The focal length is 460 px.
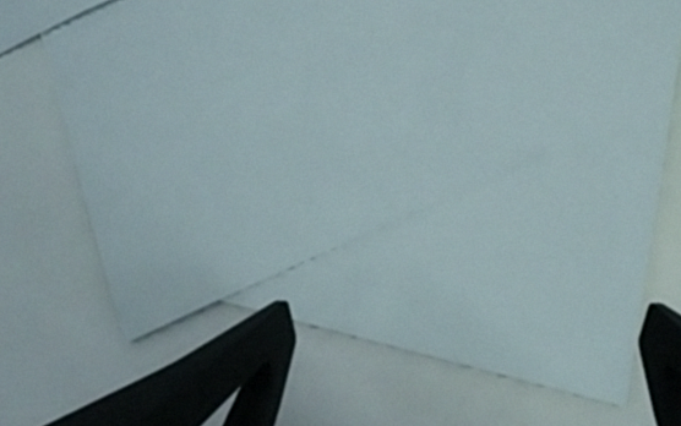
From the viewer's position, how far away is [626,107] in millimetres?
187

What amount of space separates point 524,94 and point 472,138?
3.4 cm

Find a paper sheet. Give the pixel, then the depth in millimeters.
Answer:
(332, 126), 225 millimeters

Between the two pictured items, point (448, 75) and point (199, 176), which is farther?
point (199, 176)

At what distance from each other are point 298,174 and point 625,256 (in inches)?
5.97

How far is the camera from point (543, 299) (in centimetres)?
17.7

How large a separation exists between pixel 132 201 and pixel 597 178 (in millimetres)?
211

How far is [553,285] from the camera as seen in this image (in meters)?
0.178

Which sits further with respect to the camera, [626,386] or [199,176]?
[199,176]

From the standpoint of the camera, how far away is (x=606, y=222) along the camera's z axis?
177 mm

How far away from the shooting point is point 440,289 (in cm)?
19.2

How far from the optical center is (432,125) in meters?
0.211

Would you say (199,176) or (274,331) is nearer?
(274,331)

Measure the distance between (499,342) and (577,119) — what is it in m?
0.109

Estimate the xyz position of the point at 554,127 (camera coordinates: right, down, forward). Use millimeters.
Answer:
(103, -40, 194)

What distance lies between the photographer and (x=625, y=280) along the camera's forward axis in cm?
16.9

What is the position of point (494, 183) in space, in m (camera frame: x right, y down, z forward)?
(0.074, -0.014, 0.196)

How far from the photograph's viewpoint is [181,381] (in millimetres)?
85
